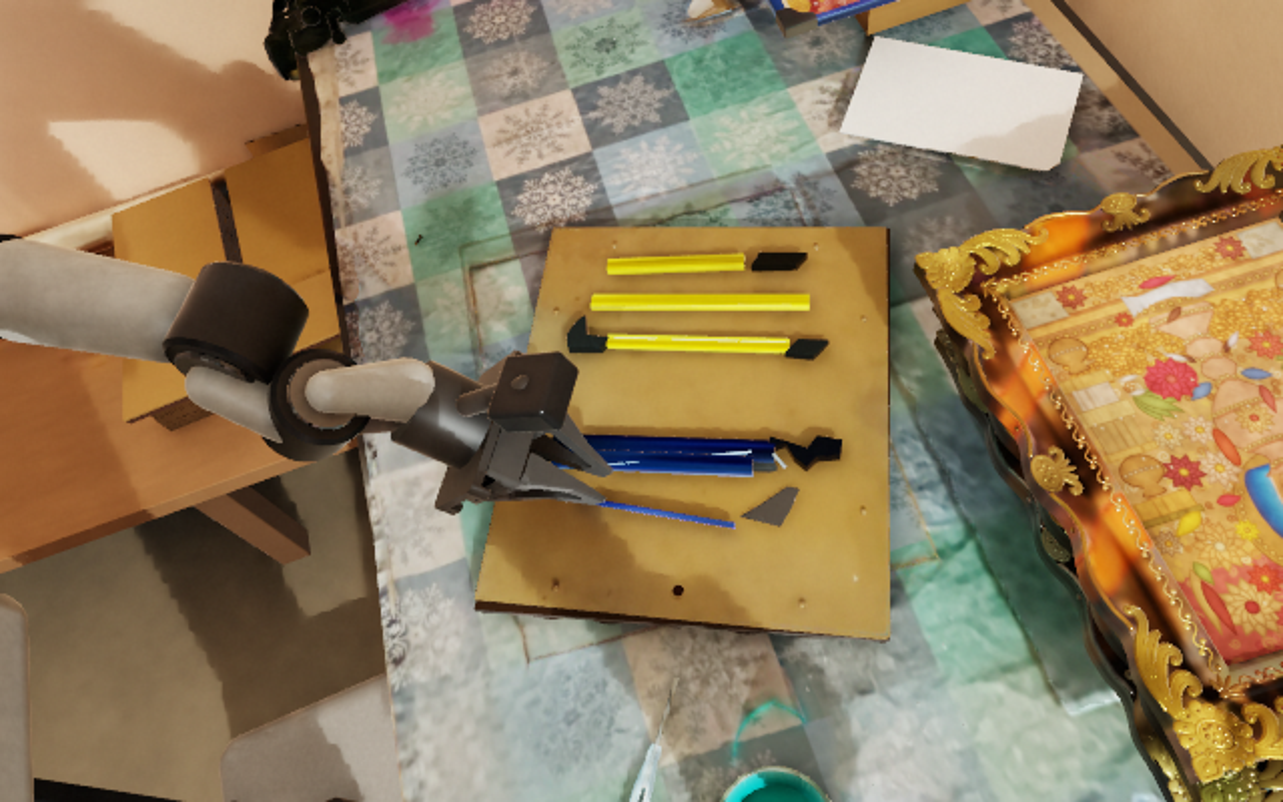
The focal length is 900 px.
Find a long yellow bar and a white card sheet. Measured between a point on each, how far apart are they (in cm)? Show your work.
Long yellow bar: pixel (580, 329), depth ≈ 73.9 cm
White card sheet: pixel (1035, 129), depth ≈ 79.1 cm
Gap across the image ≈ 43.5 cm
Depth gap = 79.1 − 73.9 = 5.2 cm
Distance = √(gap across the image² + depth gap²) = √(43.5² + 5.2²) = 43.8 cm
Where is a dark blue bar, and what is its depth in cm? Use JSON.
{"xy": [762, 446], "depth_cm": 66.4}
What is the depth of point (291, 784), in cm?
114.9
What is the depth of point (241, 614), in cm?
147.8
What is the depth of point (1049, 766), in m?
0.565
